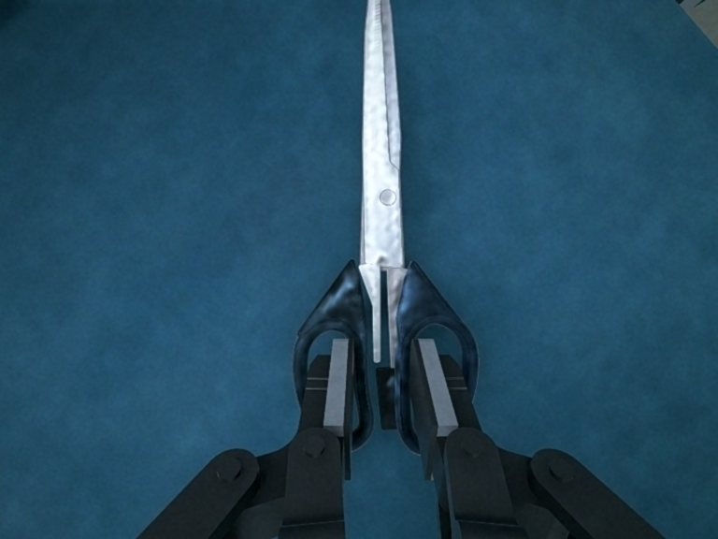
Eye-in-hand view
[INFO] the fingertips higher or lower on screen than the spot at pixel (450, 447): higher
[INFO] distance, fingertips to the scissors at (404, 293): 0.028 m
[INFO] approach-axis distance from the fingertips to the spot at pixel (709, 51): 0.113 m
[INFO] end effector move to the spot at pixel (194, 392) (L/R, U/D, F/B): 0.084 m to the left, 0.044 m down, 0.034 m forward
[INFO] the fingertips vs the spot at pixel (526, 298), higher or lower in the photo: lower
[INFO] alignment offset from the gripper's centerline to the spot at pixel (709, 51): 0.156 m to the right, 0.094 m up
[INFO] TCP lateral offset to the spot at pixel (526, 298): 0.070 m to the right
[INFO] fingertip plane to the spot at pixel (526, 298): 0.056 m
